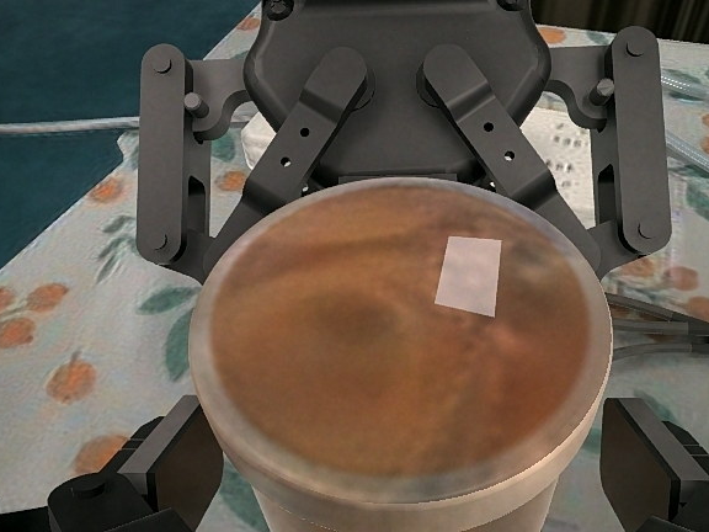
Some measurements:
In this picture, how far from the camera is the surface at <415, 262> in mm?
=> about 136 mm
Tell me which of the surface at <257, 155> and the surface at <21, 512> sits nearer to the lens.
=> the surface at <21, 512>
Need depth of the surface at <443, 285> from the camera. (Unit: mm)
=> about 131 mm
